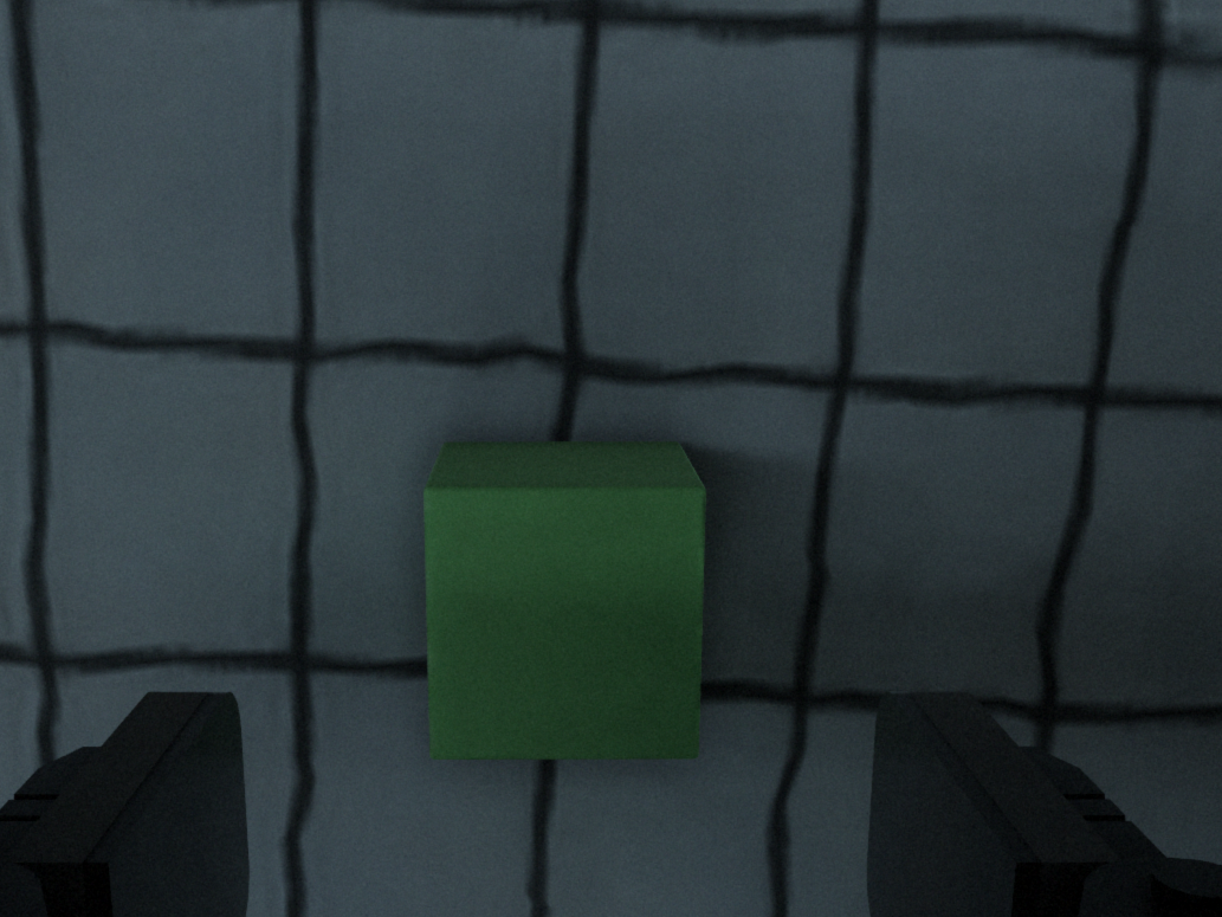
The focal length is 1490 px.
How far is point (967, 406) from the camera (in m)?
0.22
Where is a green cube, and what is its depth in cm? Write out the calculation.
Pixel: (567, 598)
Edge pixels: (426, 600), (702, 600)
Size in pixels = 702 - 426 = 276 px
Physical size: about 3.4 cm
Depth = focal length * physical size / size in pixels = 1490 * 3.4 / 276 = 18.4 cm
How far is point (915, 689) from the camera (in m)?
0.23
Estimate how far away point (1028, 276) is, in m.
0.21
